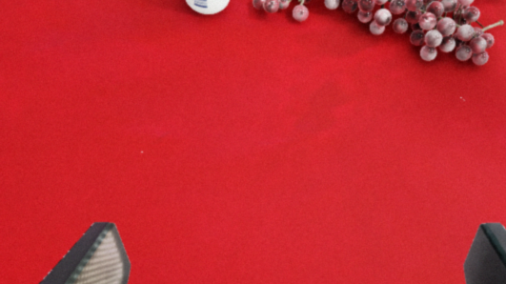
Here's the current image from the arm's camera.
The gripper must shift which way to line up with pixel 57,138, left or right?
left
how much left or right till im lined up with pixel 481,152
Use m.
0.186 m right
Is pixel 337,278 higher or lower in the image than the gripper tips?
lower
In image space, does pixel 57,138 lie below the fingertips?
no
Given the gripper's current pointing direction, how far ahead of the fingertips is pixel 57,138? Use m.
0.221 m
